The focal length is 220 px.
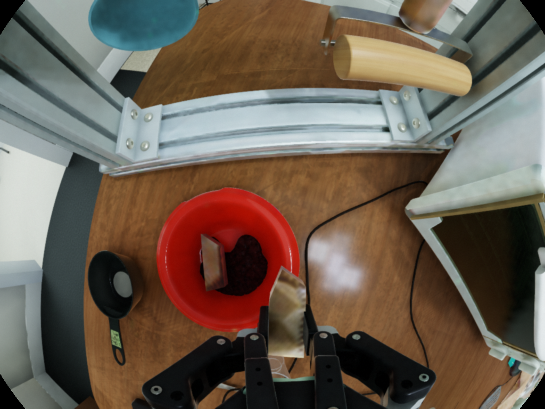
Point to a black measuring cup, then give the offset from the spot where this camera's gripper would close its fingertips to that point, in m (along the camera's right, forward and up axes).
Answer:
(104, 263), offset (-0.240, 0.079, 0.004)

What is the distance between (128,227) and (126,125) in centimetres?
13.7

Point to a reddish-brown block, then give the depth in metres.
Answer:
(213,282), 0.223 metres

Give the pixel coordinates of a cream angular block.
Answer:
(284,311)

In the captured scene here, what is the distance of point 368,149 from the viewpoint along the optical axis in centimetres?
25.2

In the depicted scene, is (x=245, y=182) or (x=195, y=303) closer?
(x=195, y=303)

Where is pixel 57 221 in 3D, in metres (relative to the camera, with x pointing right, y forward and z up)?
(-1.500, 1.022, -0.117)

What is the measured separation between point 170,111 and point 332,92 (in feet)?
0.65

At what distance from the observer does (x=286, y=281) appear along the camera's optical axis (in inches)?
5.75

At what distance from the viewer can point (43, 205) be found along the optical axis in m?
1.04

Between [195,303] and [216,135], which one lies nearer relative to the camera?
[195,303]

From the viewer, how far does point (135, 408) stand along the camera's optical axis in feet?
0.67

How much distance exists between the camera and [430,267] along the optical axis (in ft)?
0.81

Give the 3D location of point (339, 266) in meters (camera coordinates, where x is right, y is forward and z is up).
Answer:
(0.080, 0.251, -0.074)

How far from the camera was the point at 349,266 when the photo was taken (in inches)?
9.86

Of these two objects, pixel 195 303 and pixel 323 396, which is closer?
pixel 323 396

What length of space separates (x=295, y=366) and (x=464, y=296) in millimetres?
251

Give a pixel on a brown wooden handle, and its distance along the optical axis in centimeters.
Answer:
[427, 13], 7.2 centimeters

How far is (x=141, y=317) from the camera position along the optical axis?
24.2cm

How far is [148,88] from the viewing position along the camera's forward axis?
284 millimetres

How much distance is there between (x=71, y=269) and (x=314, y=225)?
1.61m
